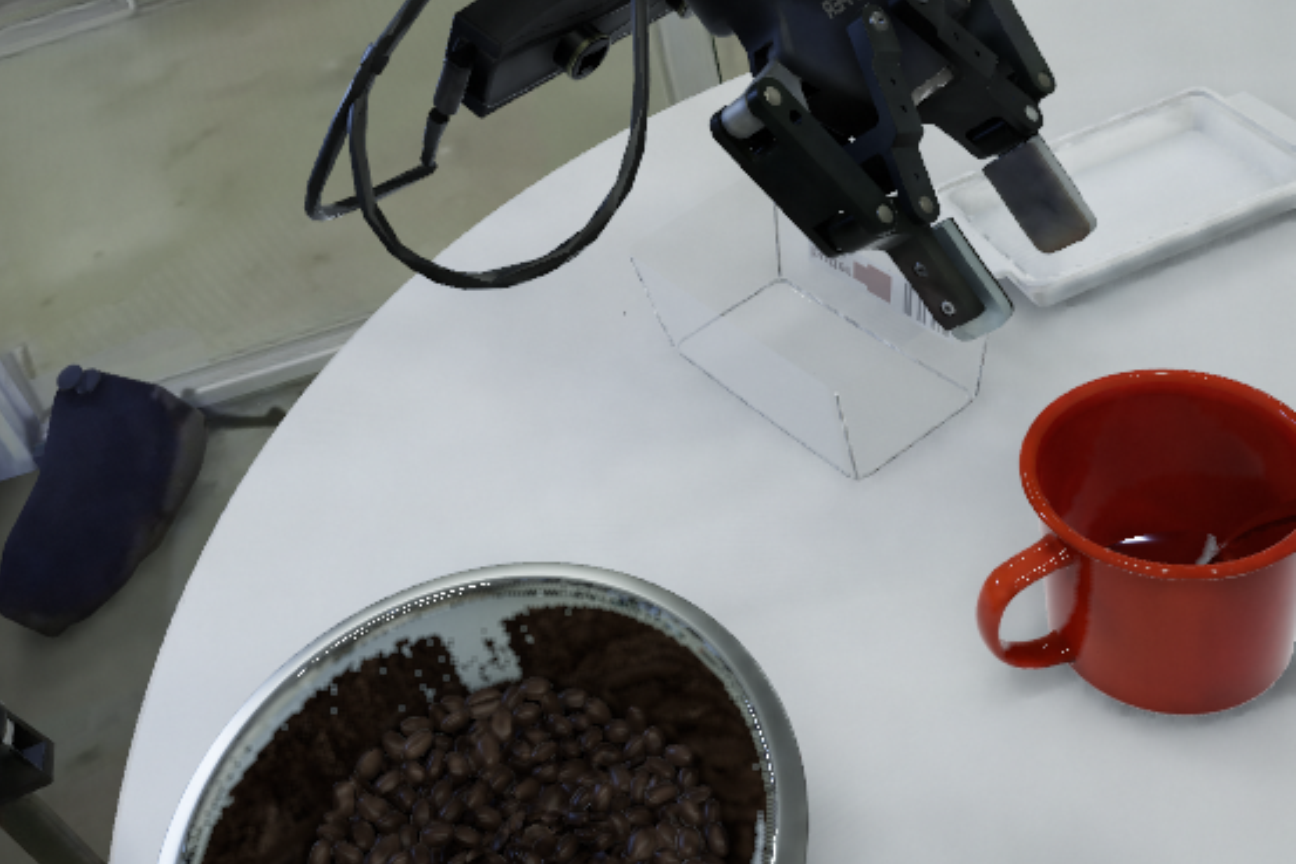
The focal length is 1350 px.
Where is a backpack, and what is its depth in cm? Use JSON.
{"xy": [106, 518], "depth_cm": 166.7}
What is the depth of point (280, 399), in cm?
196.2
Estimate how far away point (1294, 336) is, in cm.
57.0
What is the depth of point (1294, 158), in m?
0.635
